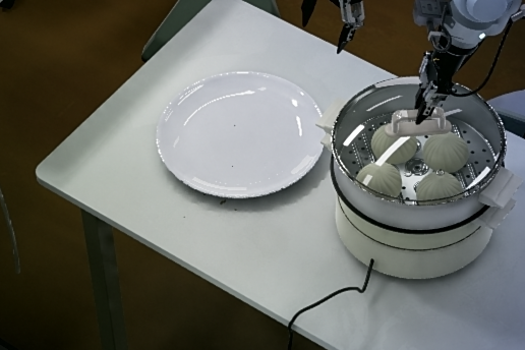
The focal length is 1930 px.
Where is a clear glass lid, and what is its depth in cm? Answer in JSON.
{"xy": [427, 160], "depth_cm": 321.2}
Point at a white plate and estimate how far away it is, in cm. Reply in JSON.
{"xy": [264, 146], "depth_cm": 356.1}
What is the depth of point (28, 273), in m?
4.356
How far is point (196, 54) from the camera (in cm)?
373.2
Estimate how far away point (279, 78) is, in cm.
364.2
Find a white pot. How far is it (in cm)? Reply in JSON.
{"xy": [408, 239], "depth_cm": 326.2}
